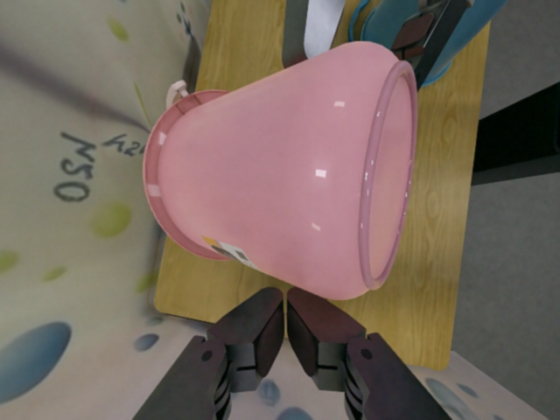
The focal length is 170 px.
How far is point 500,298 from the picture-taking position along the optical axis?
42.34 inches

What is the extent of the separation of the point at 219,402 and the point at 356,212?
109 mm

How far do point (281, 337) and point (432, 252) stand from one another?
38.5 centimetres

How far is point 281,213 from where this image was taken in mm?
69

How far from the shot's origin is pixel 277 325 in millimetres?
109

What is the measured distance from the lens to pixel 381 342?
8.5 centimetres

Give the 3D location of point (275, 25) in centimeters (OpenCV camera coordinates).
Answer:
(-1.0, -39.5, 35.4)

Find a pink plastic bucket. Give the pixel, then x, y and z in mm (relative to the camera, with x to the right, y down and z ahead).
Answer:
(273,168), at (-3, -17, 68)

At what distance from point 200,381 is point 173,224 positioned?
13.6 cm

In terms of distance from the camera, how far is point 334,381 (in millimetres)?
92

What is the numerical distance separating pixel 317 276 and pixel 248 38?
49.0 centimetres

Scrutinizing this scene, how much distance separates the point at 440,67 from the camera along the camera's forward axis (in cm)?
32.1

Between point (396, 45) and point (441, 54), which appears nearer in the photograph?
point (396, 45)

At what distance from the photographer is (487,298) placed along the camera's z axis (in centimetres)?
107.4

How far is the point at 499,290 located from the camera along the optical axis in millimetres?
1078

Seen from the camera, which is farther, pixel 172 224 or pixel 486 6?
pixel 486 6

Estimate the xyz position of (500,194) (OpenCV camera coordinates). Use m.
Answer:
(1.469, -0.102, 1.102)

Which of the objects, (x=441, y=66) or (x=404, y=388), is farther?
(x=441, y=66)
